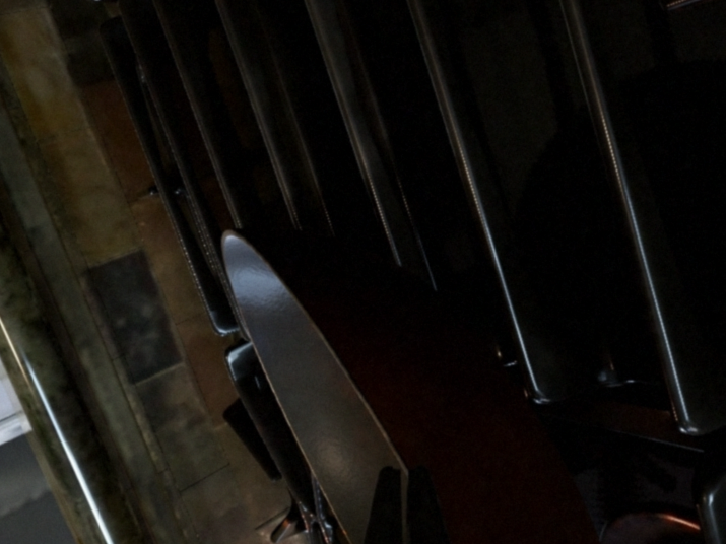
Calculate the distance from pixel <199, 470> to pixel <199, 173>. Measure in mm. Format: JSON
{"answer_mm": 252}
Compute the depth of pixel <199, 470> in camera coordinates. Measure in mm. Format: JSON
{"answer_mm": 600}
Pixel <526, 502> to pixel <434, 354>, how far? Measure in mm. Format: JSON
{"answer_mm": 37}
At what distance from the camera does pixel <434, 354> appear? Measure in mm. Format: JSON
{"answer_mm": 163}
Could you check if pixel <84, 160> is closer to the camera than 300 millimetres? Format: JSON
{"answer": false}
